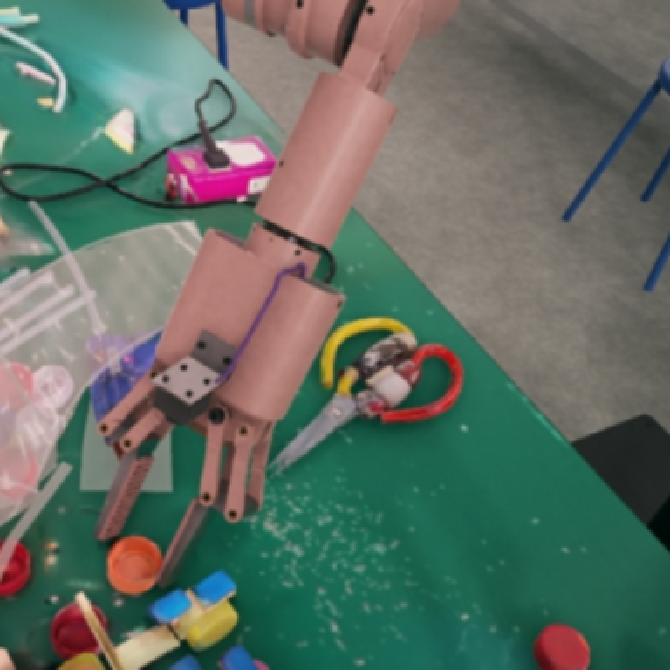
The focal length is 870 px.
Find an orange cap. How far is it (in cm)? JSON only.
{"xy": [143, 555], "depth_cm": 55.1}
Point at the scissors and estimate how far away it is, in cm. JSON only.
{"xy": [341, 412], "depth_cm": 65.7}
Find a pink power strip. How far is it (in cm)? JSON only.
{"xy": [205, 185], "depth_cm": 82.7}
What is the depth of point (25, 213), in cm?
79.5
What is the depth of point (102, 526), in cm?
52.9
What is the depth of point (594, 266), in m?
2.162
